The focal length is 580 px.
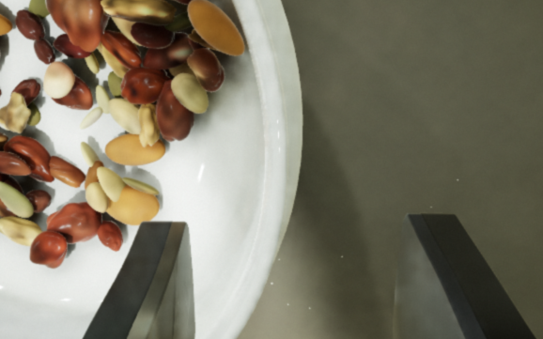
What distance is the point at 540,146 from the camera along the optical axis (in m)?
0.165

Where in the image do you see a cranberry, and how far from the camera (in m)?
(49, 248), 0.179 m

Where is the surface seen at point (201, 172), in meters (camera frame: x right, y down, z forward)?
(-0.021, 0.001, 0.171)

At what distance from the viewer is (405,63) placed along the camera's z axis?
6.51 inches

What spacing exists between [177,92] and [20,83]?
0.056 meters

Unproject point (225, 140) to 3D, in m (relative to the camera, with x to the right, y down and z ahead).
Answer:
(-0.013, -0.008, 0.163)

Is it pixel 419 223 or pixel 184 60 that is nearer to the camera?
pixel 419 223

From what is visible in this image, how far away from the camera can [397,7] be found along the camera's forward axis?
161 millimetres

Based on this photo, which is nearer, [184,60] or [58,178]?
[184,60]

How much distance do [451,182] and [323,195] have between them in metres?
0.040

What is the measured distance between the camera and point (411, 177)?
0.176m

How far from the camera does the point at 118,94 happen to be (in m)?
0.172

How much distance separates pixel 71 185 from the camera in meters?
0.184

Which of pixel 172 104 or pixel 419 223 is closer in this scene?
pixel 419 223

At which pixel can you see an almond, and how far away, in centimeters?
(131, 146), 17.2 centimeters

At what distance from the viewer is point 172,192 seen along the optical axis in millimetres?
177

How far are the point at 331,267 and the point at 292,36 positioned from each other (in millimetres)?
77

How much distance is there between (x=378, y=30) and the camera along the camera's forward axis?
164mm

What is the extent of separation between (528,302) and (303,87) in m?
0.099
